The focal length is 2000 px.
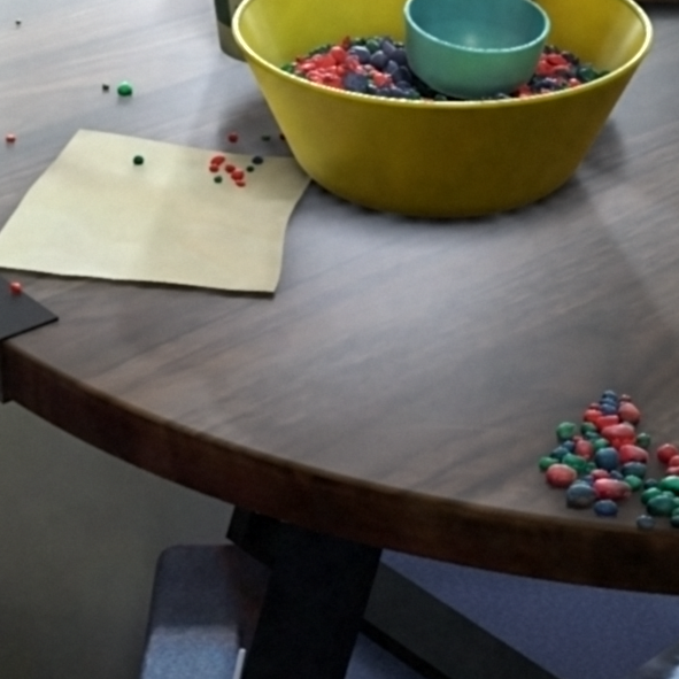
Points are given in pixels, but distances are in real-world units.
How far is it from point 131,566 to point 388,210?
1.151 metres

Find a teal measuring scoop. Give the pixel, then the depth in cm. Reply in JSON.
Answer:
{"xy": [490, 40], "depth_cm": 87.7}

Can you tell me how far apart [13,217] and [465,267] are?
18.8cm

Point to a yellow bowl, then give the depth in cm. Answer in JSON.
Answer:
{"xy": [283, 21], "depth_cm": 88.1}

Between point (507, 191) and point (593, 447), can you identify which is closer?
point (593, 447)

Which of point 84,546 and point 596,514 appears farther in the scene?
point 84,546

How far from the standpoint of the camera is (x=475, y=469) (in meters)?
0.669

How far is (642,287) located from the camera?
30.66 inches

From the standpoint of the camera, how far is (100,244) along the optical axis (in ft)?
2.628

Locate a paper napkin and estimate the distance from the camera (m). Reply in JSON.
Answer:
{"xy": [130, 239], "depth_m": 0.803}

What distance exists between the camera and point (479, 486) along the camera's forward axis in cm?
66.1

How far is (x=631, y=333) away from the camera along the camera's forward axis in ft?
2.454

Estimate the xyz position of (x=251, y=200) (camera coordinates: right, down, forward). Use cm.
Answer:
(-3.7, -5.8, 83.4)

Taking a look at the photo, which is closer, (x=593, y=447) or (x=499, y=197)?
(x=593, y=447)

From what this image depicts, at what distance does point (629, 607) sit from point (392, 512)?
67.9 centimetres

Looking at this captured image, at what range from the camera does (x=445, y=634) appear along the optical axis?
126.0 centimetres

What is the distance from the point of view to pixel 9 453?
1850 millimetres

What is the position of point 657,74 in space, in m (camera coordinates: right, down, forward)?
(0.153, -0.128, 0.964)

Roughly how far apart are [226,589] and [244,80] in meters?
0.466

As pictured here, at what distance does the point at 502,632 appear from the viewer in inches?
50.57
